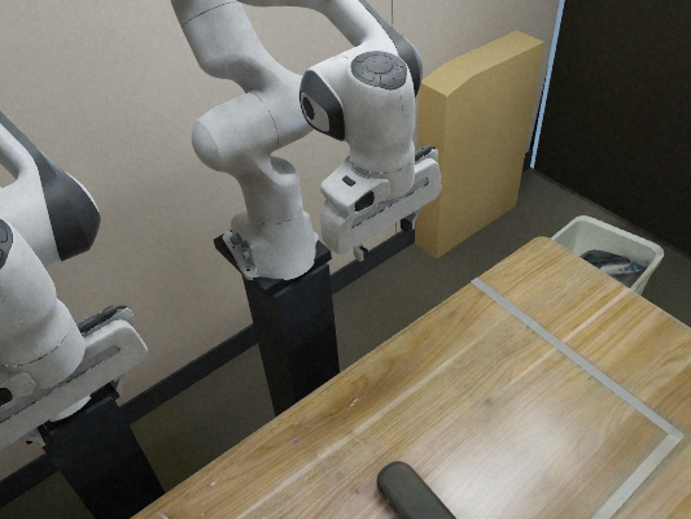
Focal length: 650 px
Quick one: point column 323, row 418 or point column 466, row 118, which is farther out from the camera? Point column 466, row 118.
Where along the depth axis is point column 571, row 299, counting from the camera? 4.2 ft.
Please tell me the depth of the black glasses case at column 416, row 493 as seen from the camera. 3.2 ft.
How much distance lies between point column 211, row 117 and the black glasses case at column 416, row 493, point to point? 2.2 ft.
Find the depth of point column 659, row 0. 7.0 ft.
